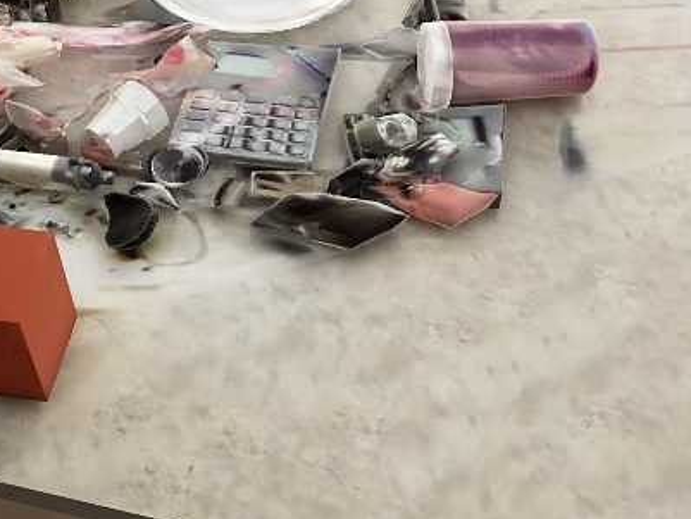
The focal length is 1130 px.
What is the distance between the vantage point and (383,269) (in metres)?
0.95

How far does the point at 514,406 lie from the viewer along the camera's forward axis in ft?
2.87

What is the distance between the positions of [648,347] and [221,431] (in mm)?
350

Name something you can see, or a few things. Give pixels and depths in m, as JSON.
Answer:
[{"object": "purple tub", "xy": [476, 45], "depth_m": 1.022}, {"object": "white cylinder", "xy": [57, 173], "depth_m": 0.980}]

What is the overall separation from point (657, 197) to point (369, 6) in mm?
365

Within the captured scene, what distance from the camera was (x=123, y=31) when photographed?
110.1 cm

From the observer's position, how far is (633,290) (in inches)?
37.22

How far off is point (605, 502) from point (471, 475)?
102 mm

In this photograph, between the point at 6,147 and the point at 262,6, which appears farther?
the point at 262,6

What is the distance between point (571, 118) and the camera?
1.07 meters

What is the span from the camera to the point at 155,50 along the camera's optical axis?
43.92 inches

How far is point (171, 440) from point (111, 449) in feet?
0.14

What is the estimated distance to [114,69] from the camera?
1098 mm

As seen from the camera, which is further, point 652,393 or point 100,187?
point 100,187

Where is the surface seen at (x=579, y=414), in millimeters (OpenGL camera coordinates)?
(184, -122, -870)

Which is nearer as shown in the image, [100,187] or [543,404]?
[543,404]

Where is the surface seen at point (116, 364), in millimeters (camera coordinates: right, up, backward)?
(-175, -81, -894)

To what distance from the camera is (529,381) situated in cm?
88.8
